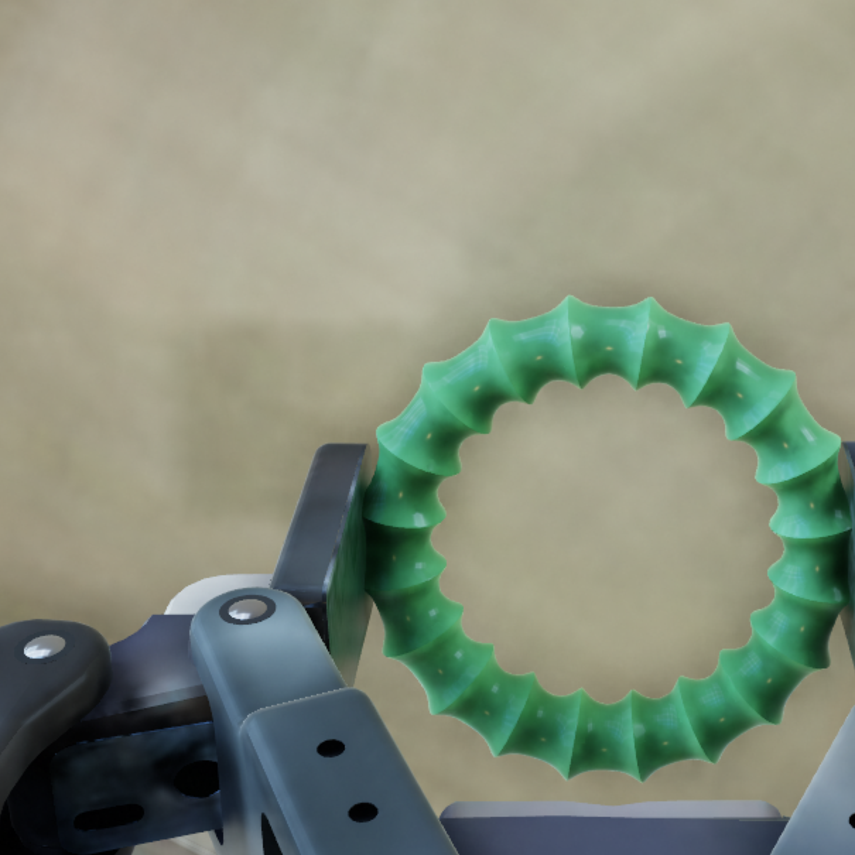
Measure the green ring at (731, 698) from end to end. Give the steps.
Actual size ≈ 6.0 cm
Endpoints: (366, 534), (849, 543)
Size in the image = sqrt((849 - 366)^2 + (543 - 534)^2) = 483 px
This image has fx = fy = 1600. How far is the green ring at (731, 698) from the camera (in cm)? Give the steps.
Depth = focal length * actual size / size in the image = 1600 * 6.0 / 483 = 19.9 cm
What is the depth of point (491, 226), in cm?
22.9
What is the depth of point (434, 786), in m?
0.25
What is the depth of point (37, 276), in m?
0.23
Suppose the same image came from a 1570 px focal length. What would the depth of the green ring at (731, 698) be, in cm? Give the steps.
Depth = focal length * actual size / size in the image = 1570 * 6.0 / 483 = 19.5 cm
